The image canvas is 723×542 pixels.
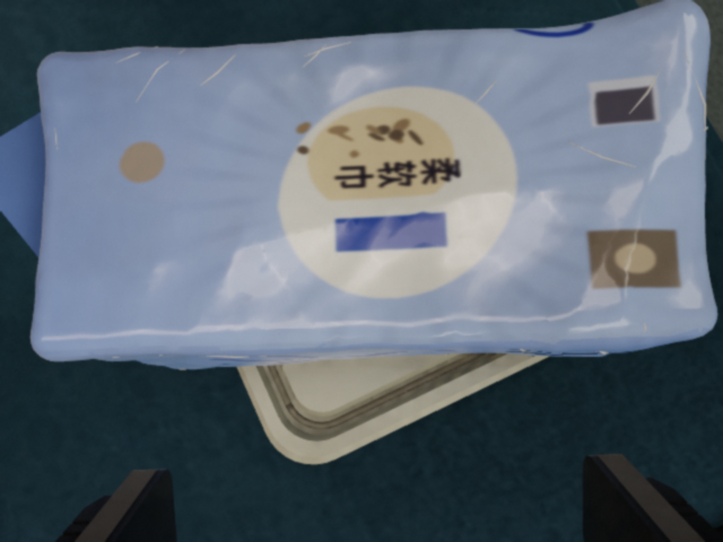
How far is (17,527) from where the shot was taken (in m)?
0.39

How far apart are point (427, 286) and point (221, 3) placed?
0.31 meters

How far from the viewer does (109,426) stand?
396mm

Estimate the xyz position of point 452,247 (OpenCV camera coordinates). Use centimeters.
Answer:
(2.5, -0.6, 18.9)

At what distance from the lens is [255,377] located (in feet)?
1.02

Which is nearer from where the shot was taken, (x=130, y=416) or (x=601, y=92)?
(x=601, y=92)

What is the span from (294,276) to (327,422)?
0.14 meters

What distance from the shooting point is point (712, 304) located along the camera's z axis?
0.18m

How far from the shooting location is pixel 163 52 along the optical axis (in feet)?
0.67

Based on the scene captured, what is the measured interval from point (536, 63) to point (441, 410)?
232 mm

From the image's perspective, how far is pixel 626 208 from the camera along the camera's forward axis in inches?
7.17

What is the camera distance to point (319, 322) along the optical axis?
0.19m

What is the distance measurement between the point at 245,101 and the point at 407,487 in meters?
0.25

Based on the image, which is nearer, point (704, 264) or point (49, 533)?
point (704, 264)

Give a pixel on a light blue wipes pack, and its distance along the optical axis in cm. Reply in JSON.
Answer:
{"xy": [398, 217], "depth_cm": 19.1}

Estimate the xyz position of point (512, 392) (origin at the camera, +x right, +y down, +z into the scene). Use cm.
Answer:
(8.4, 6.8, 38.0)

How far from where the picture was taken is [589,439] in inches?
14.69

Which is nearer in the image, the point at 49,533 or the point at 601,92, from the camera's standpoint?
the point at 601,92
